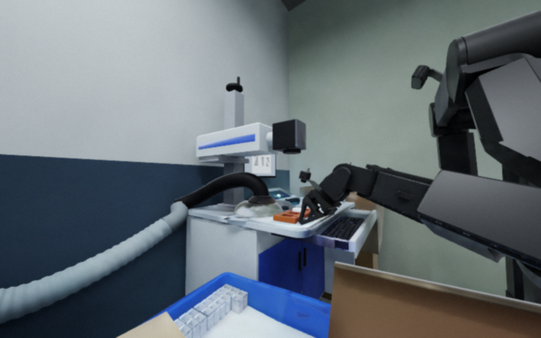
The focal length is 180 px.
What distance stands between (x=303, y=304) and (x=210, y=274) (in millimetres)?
509

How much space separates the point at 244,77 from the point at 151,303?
5.101 feet

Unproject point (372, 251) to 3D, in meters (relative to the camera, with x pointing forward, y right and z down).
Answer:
(1.192, 0.679, 0.549)

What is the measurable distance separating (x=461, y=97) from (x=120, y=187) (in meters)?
1.141

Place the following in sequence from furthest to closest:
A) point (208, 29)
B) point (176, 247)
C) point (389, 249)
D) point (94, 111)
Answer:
point (389, 249) → point (208, 29) → point (176, 247) → point (94, 111)

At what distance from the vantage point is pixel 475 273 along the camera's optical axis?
3.803 ft

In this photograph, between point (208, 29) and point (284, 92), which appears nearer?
point (208, 29)

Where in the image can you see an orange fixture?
[291,218]

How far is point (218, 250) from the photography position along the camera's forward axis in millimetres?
829

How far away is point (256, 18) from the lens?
160.1 centimetres

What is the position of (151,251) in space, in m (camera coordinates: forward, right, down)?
(0.872, -0.579, 0.398)

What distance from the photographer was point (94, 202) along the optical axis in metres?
0.715

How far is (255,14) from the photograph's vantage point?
1.586 meters

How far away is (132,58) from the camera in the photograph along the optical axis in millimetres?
833

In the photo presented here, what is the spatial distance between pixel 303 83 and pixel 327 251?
5.431 feet

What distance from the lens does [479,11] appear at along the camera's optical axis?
1186 millimetres

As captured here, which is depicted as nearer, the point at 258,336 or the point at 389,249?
the point at 258,336

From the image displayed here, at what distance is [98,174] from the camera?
0.726 m
